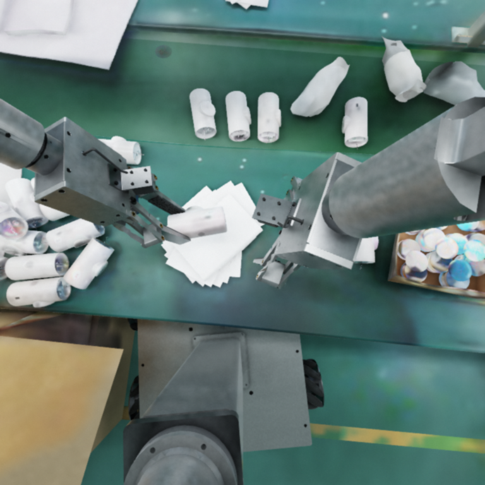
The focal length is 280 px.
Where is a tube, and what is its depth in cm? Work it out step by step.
Pixel: (215, 218)
Opposite edges: (193, 206), (199, 237)
Apparent span = √((199 - 193)² + (237 - 206)²) = 32 px
Real span ≈ 5.4 cm
Depth = focal length · real span / apparent span = 280 · 5.4 / 32 = 47.2 cm
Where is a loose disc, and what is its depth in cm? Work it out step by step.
Pixel: (437, 234)
Opposite edges: (426, 245), (439, 229)
Apparent span = √((439 - 426)² + (245 - 229)²) = 21 px
Real span ≈ 4.1 cm
Depth = focal length · real span / apparent span = 280 · 4.1 / 21 = 54.7 cm
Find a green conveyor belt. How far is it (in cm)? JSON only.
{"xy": [379, 51], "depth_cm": 64.7}
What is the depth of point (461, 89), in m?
0.576
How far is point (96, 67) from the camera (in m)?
0.619
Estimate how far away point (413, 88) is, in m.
0.556
